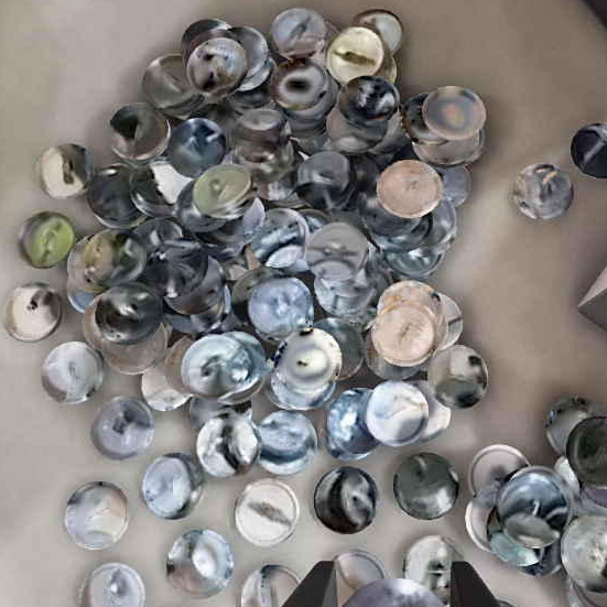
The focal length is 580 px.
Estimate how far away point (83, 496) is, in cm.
18.3
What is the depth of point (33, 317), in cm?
19.3
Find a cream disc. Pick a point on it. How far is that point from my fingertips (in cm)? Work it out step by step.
Where the fingertips would meet: at (393, 589), depth ~ 10.4 cm
Cream disc: at (368, 58), depth ~ 19.8 cm
Ahead = object depth - fingertip depth = 19.8 - 10.4 = 9.4 cm
Right of the fingertips ~ -0.7 cm
Down from the fingertips ~ -13.9 cm
Straight-line distance = sqrt(ahead**2 + right**2 + down**2) = sqrt(9.4**2 + (-0.7)**2 + (-13.9)**2) = 16.8 cm
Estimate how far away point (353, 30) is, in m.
0.198
